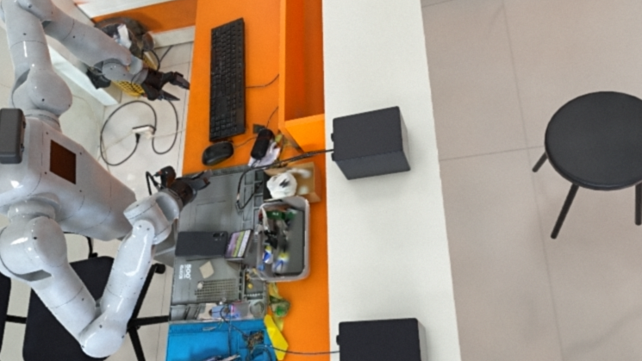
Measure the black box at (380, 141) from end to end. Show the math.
Physical size ≈ 17.3 cm
Edge pixels: (333, 148), (408, 137)
Apparent size = √((408 - 333)² + (148 - 137)²) = 76 px
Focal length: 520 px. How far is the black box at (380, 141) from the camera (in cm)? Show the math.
Depth = focal length × physical size / apparent size = 520 × 17.3 / 76 = 118.4 cm
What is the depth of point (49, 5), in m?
1.397
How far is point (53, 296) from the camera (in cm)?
116.4
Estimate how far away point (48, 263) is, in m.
1.108
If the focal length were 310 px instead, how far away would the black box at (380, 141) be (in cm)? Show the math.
Depth = focal length × physical size / apparent size = 310 × 17.3 / 76 = 70.6 cm
